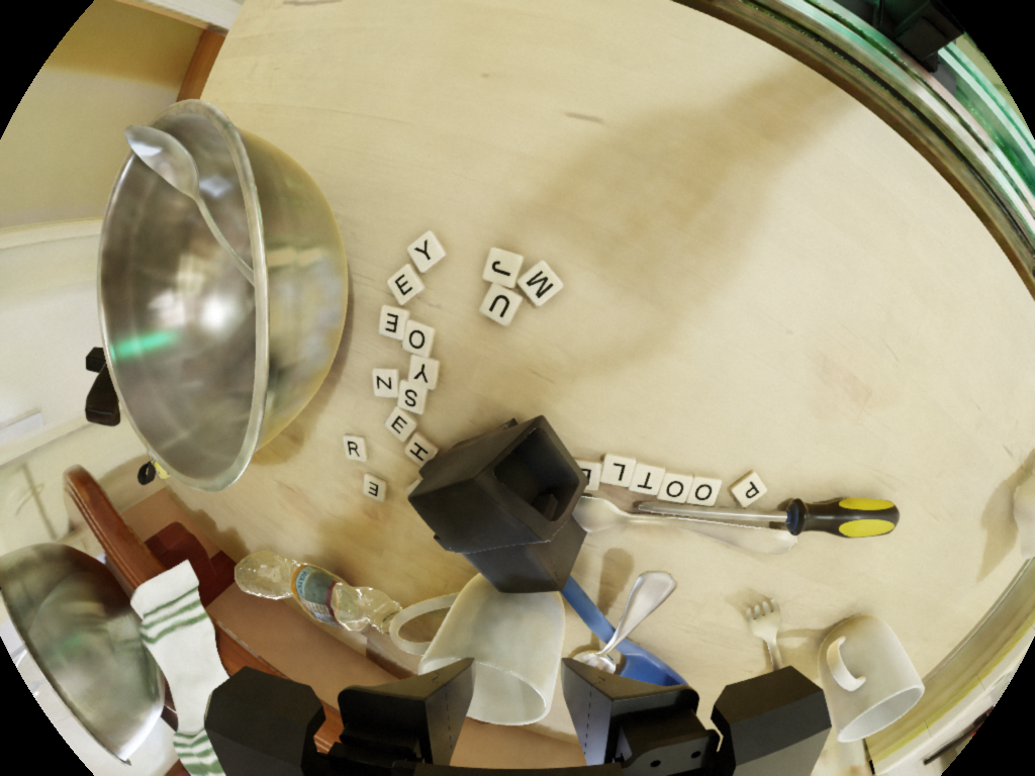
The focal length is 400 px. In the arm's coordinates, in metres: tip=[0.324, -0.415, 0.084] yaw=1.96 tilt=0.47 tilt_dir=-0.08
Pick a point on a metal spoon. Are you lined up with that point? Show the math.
Metal spoon: at (636, 612)
Where the gripper would land: (539, 589)
Error right in the image ≈ 0.061 m
Error up in the image ≈ -0.035 m
Image right, in the arm's axes = (cos(yaw), sin(yaw)) = (cos(1.96), sin(1.96)) = (-0.379, 0.925)
Image up, in the arm's axes = (-sin(yaw), cos(yaw)) = (-0.925, -0.379)
Move = error right * image right + error up * image up = 0.061 * (-0.379, 0.925) + (-0.035) * (-0.925, -0.379) = (0.009, 0.070) m
Goal = tip + move = (0.324, -0.415) + (0.009, 0.070) = (0.333, -0.345) m
Distance to move = sqrt(0.009^2 + 0.070^2) = 0.071 m
Lined up (within 0.02 m)? 0.071 >= 0.02, so no
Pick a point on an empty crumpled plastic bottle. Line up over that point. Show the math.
Empty crumpled plastic bottle: at (320, 599)
Where the gripper would land: (539, 589)
Error right in the image ≈ -0.186 m
Error up in the image ≈ -0.086 m
Image right, in the arm's axes = (cos(yaw), sin(yaw)) = (cos(1.96), sin(1.96)) = (-0.379, 0.925)
Image up, in the arm's axes = (-sin(yaw), cos(yaw)) = (-0.925, -0.379)
Move = error right * image right + error up * image up = -0.186 * (-0.379, 0.925) + (-0.086) * (-0.925, -0.379) = (0.150, -0.139) m
Goal = tip + move = (0.324, -0.415) + (0.150, -0.139) = (0.474, -0.554) m
Distance to move = sqrt(0.150^2 + (-0.139)^2) = 0.205 m
Already lined up (within 0.02 m)? 0.205 >= 0.02, so no
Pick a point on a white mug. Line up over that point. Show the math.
White mug: at (848, 657)
Where the gripper would land: (539, 589)
Error right in the image ≈ 0.259 m
Error up in the image ≈ -0.093 m
Image right, in the arm's axes = (cos(yaw), sin(yaw)) = (cos(1.96), sin(1.96)) = (-0.379, 0.925)
Image up, in the arm's axes = (-sin(yaw), cos(yaw)) = (-0.925, -0.379)
Move = error right * image right + error up * image up = 0.259 * (-0.379, 0.925) + (-0.093) * (-0.925, -0.379) = (-0.012, 0.275) m
Goal = tip + move = (0.324, -0.415) + (-0.012, 0.275) = (0.312, -0.140) m
Distance to move = sqrt((-0.012)^2 + 0.275^2) = 0.275 m
Already lined up (within 0.02 m)? 0.275 >= 0.02, so no
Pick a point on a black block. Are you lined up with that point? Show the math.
Black block: at (522, 473)
Where the gripper would land: (539, 589)
Error right in the image ≈ -0.015 m
Error up in the image ≈ 0.063 m
Image right, in the arm's axes = (cos(yaw), sin(yaw)) = (cos(1.96), sin(1.96)) = (-0.379, 0.925)
Image up, in the arm's axes = (-sin(yaw), cos(yaw)) = (-0.925, -0.379)
Move = error right * image right + error up * image up = -0.015 * (-0.379, 0.925) + 0.063 * (-0.925, -0.379) = (-0.053, -0.038) m
Goal = tip + move = (0.324, -0.415) + (-0.053, -0.038) = (0.271, -0.453) m
Distance to move = sqrt((-0.053)^2 + (-0.038)^2) = 0.065 m
Lined up (within 0.02 m)? 0.065 >= 0.02, so no
